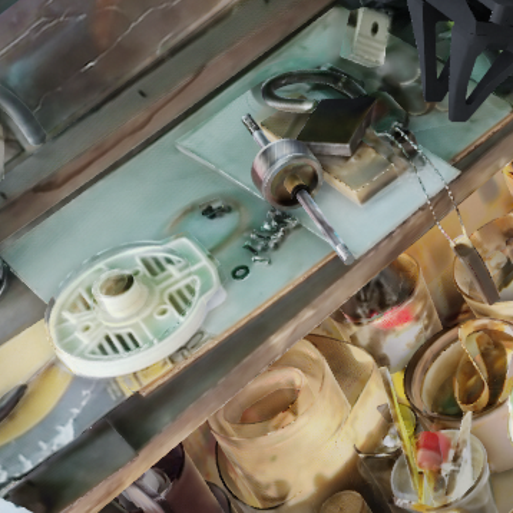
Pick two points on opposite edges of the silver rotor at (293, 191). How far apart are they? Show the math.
Real span ≈ 4.2 cm
Endpoints: (273, 207), (322, 170)
Span in pixels = √((322 - 273)² + (207 - 170)²) = 61 px
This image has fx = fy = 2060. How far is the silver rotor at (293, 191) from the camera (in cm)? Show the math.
Depth = focal length × real span / span in pixels = 2060 × 4.2 / 61 = 141.8 cm
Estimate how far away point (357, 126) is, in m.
1.412
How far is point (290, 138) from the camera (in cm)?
144.4
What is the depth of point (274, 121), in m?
1.462
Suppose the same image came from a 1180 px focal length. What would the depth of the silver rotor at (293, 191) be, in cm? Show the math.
Depth = focal length × real span / span in pixels = 1180 × 4.2 / 61 = 81.2 cm
